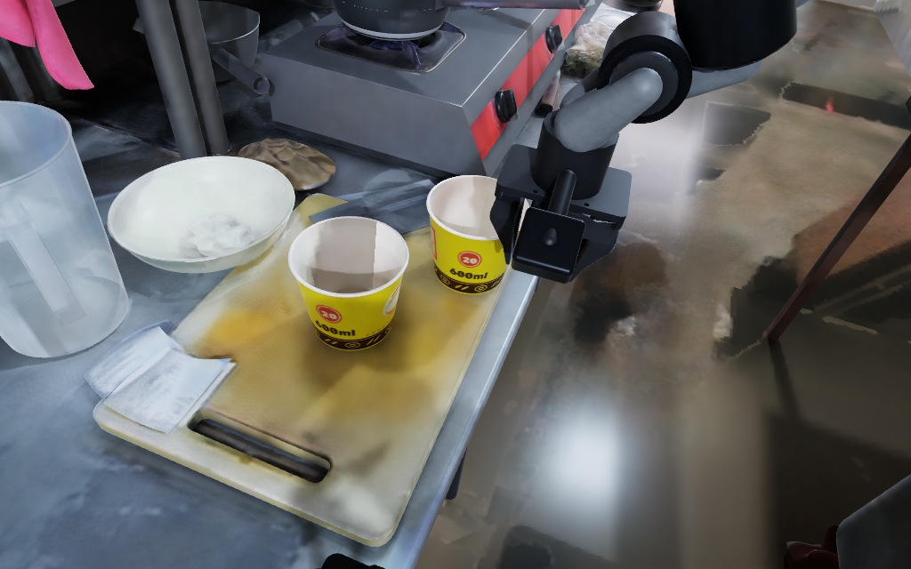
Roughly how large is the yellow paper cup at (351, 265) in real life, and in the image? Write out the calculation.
Real size ≈ 13.7 cm
Opposite edges: (333, 217), (381, 340)
Apparent size = sqrt((381 - 333)^2 + (340 - 217)^2) = 132 px
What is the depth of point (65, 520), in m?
0.45
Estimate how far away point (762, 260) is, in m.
2.09
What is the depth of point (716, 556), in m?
1.29
